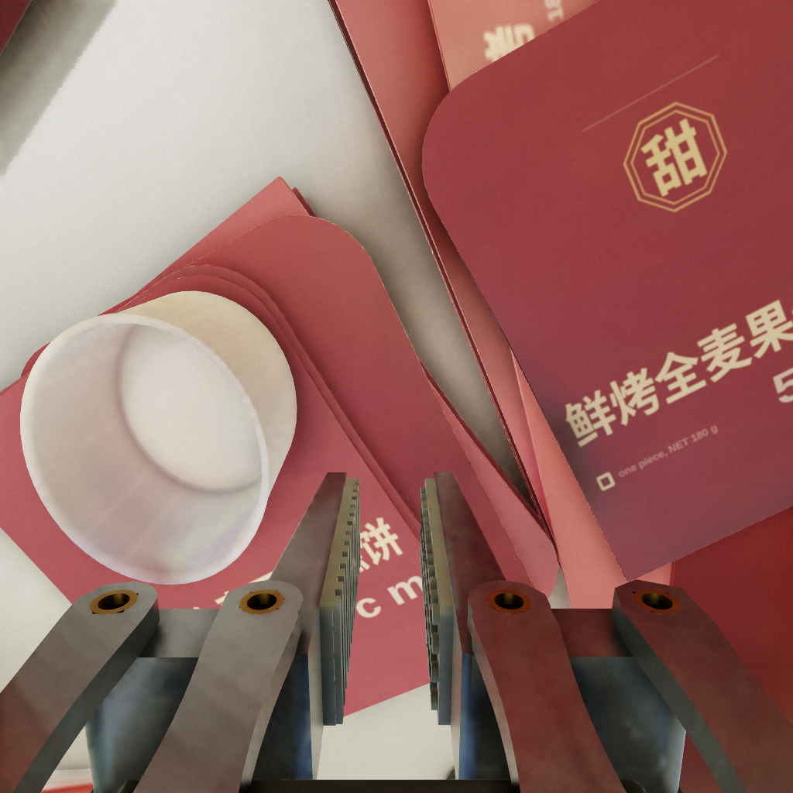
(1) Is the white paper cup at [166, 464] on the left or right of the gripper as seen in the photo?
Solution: Left, as far as I can tell.
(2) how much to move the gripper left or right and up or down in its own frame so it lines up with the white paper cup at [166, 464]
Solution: You'd move 89 mm to the left and 20 mm down.
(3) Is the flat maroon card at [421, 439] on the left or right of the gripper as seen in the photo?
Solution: Right, as far as I can tell.
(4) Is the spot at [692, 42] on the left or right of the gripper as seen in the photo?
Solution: Right, as far as I can tell.
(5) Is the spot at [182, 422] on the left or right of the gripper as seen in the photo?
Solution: Left, as far as I can tell.
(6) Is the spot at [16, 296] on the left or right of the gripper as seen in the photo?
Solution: Left, as far as I can tell.
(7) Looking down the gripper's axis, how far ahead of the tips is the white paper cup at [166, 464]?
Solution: 96 mm from the fingertips.
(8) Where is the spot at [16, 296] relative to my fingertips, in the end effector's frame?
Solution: The TCP reaches the spot at [16, 296] after a tool-frame translation of 152 mm to the left, 43 mm up and 119 mm forward.
